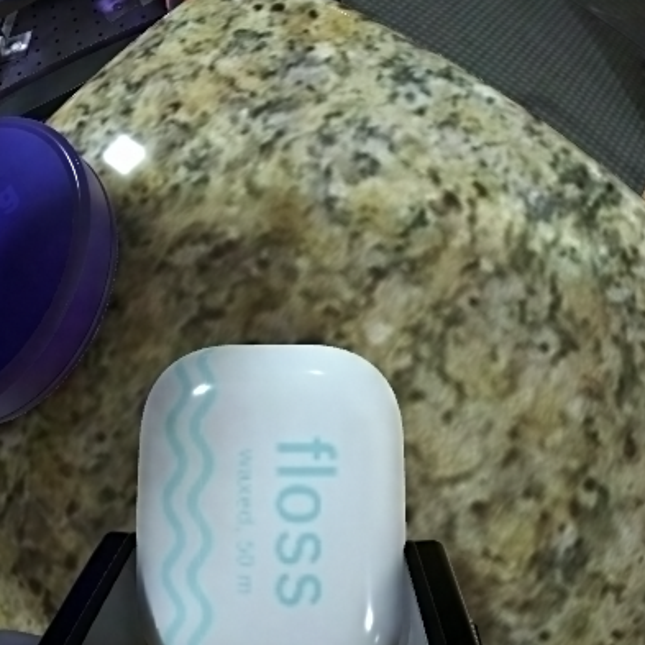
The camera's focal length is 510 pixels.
**Question:** With depth held fixed, what translation aligns the gripper with point (118,89)? Reply in plain English.
**Answer:** Adjust 2.9 inches to the left and 5.0 inches up.

**Question:** How much higher or lower than the tool line is point (440,112), as seen by the wrist camera? Reply in plain English.
**Answer:** Target offset 4.4 inches up.

**Question:** Would the gripper still be short of point (118,89) after advancing 3 inches in the direction it points? Answer yes or no.
**Answer:** Yes.

